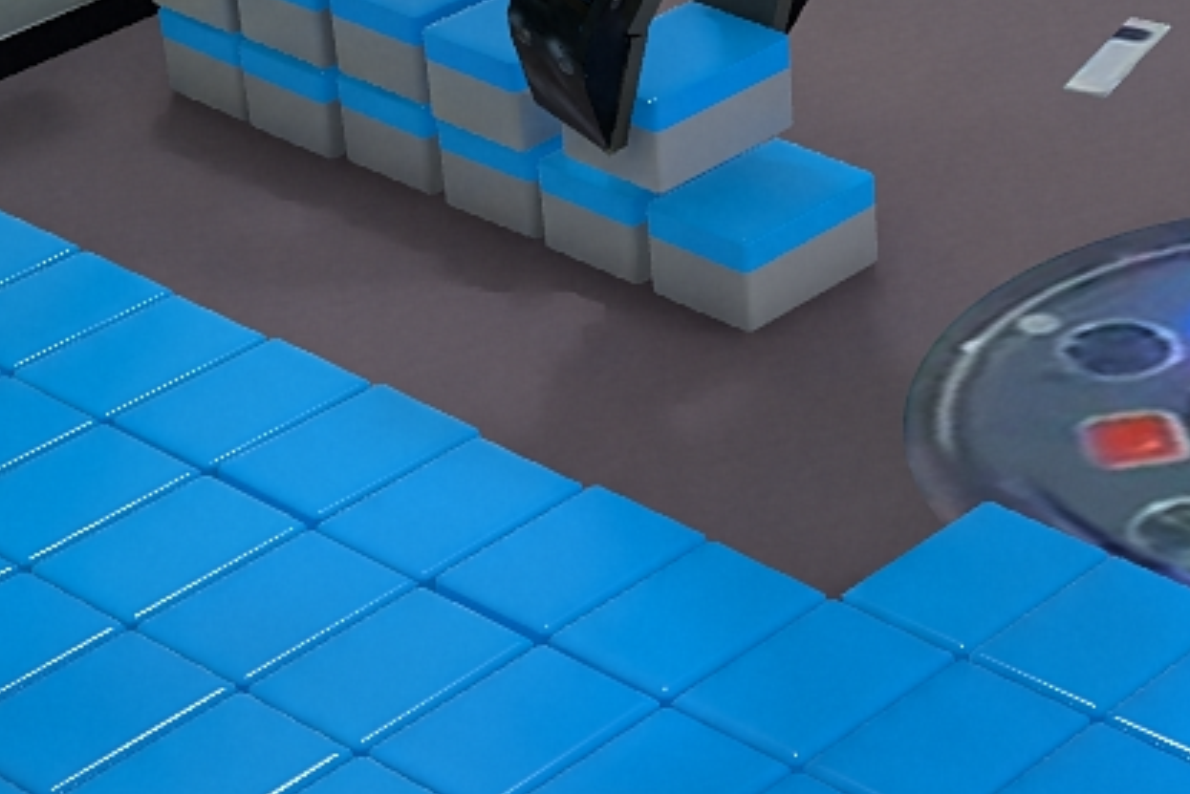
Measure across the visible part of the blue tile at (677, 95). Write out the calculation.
Actual span ≈ 6.5 cm
Edge pixels: (566, 154), (787, 38)
Apparent span = √((787 - 566)² + (154 - 38)²) = 250 px
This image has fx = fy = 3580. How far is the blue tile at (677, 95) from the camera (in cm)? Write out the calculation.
Depth = focal length × actual span / apparent span = 3580 × 6.5 / 250 = 93.1 cm
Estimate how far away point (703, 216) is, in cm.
92.7
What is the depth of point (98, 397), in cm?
85.5
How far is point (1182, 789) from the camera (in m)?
0.721
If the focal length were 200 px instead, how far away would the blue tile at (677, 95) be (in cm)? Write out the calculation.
Depth = focal length × actual span / apparent span = 200 × 6.5 / 250 = 5.2 cm
